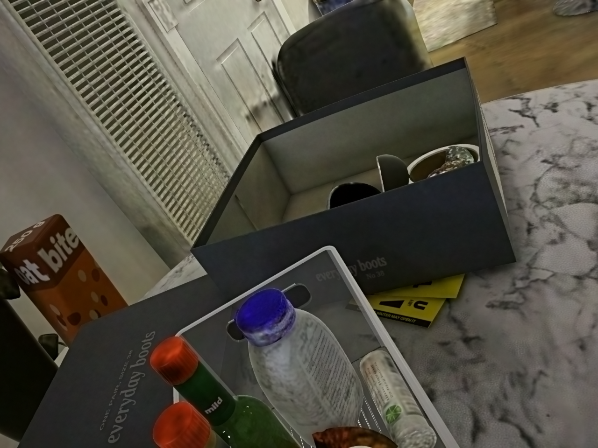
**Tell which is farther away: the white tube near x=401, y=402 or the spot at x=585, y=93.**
the spot at x=585, y=93

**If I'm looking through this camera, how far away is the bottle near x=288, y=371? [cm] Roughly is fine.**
35 centimetres

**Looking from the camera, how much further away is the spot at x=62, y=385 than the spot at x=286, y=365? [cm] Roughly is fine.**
26 centimetres

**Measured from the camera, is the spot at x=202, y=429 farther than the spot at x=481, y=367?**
no

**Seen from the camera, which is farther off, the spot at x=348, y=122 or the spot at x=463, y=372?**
the spot at x=348, y=122

